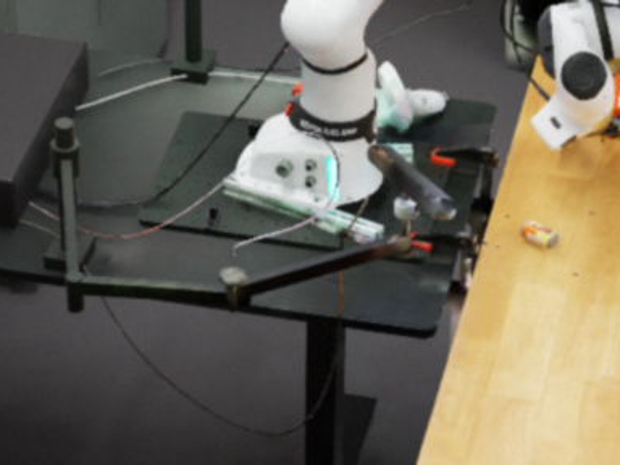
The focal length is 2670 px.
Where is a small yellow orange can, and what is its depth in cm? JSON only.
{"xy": [527, 228], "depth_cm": 404.8}
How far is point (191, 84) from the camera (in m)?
4.390
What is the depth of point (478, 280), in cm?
398.3
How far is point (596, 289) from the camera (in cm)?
397.0
